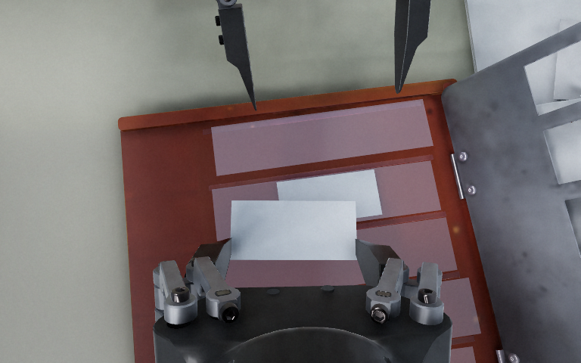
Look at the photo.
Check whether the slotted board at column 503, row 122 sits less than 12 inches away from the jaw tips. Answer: yes
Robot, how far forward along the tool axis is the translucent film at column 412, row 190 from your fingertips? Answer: 5.8 centimetres
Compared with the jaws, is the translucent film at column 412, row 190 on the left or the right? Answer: right
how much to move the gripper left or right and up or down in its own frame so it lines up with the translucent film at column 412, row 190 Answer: 9.4 centimetres to the right; 2.1 centimetres up
